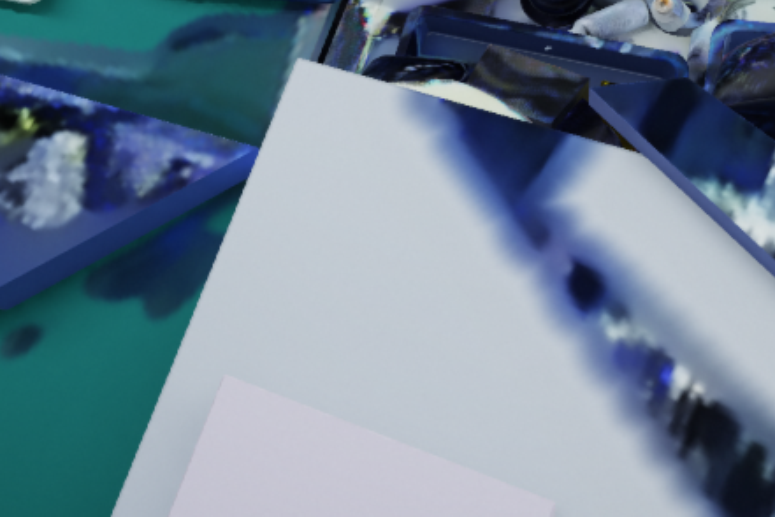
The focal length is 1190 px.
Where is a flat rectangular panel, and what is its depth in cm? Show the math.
Pixel: (710, 160)
Edges: (695, 202), (761, 131)
Span in the image = sqrt((761 - 695)^2 + (202 - 131)^2) = 97 px
Real span: about 8.4 cm
Distance = focal length * real span / span in the image = 1190 * 8.4 / 97 = 103.1 cm
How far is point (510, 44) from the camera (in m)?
1.389
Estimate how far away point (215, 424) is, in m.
1.038
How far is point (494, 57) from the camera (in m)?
1.295
